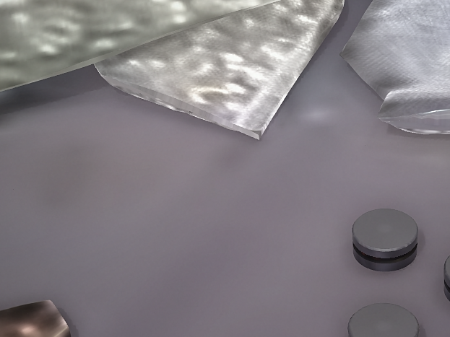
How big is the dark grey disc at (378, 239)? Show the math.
Actual span ≈ 3.3 cm
Edge pixels: (352, 239), (417, 239)
Span in the image = 417 − 352 = 65 px
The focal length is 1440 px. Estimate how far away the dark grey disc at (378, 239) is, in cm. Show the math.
Distance from the camera = focal length × actual span ÷ span in the image = 1440 × 3.3 ÷ 65 = 73.1 cm
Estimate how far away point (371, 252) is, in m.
0.73
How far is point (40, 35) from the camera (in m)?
0.86
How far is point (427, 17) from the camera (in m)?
0.88
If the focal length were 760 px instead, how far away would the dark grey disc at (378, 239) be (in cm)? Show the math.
Distance from the camera = focal length × actual span ÷ span in the image = 760 × 3.3 ÷ 65 = 38.6 cm
